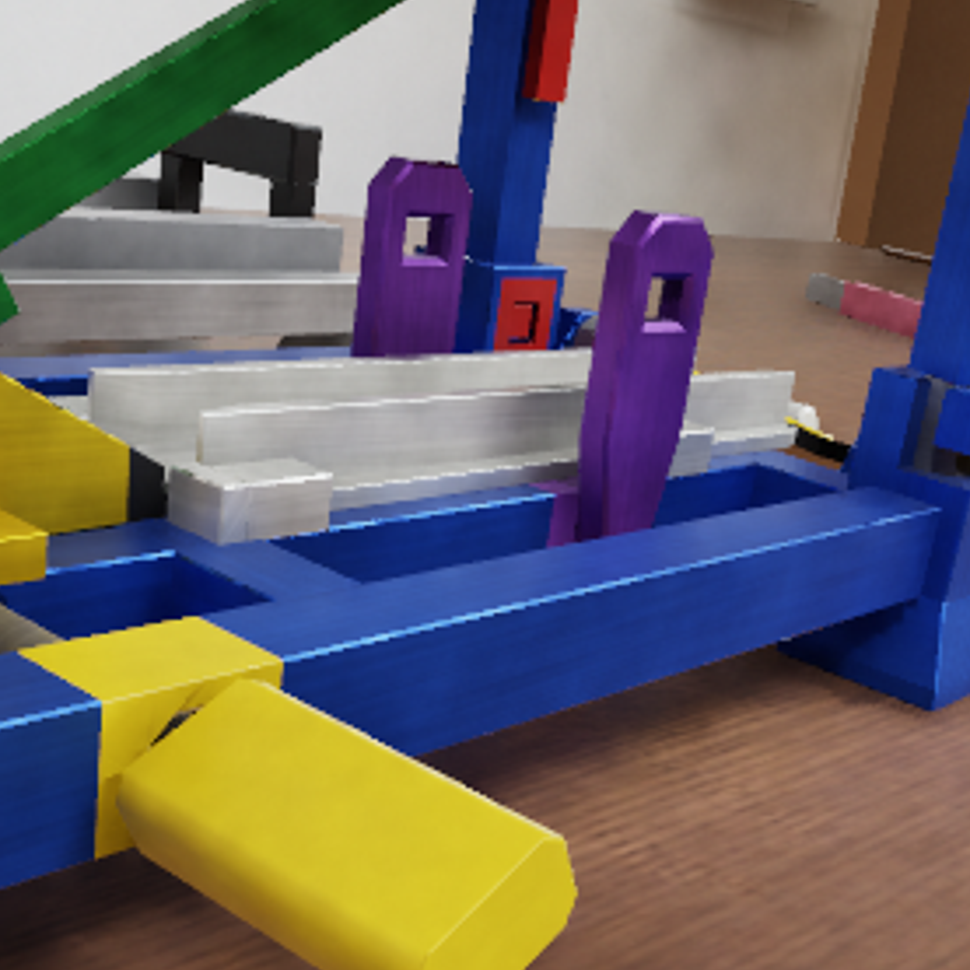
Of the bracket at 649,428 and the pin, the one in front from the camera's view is the pin.
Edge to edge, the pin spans 1.7 cm.
